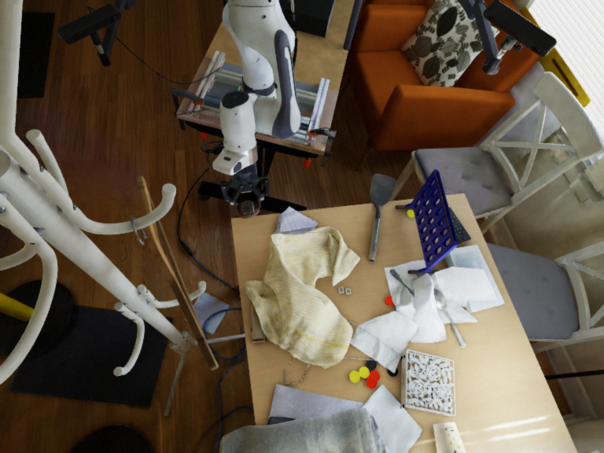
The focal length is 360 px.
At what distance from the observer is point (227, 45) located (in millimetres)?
1646

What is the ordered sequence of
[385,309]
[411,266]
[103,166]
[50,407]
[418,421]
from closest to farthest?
[418,421] < [385,309] < [411,266] < [50,407] < [103,166]

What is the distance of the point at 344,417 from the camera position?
963 mm

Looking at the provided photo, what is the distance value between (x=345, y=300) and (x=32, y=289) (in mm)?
1538

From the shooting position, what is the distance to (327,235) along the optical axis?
123.6cm

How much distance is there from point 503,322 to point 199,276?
139.6 cm

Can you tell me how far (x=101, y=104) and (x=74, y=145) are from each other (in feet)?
1.122

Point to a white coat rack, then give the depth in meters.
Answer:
(18, 191), 0.366 meters

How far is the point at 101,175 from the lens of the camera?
209.9 centimetres

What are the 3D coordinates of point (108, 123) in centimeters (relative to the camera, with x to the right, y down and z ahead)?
(-120.2, -64.4, 226.8)

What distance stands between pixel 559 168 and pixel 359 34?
1.285 meters

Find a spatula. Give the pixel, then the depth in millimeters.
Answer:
(378, 189), 1354 millimeters

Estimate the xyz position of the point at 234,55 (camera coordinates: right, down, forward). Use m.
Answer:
(-0.300, -0.763, 1.624)

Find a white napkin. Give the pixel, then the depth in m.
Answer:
(423, 309), 1.156 m

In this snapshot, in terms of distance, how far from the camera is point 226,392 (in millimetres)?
1683

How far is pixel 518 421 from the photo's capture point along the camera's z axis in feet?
3.531

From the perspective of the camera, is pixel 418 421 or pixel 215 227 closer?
pixel 418 421

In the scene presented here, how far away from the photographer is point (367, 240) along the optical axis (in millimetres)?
1283

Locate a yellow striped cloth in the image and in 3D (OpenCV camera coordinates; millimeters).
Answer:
(283, 297), at (-53, 205, 1051)

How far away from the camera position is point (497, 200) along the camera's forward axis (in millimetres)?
1747
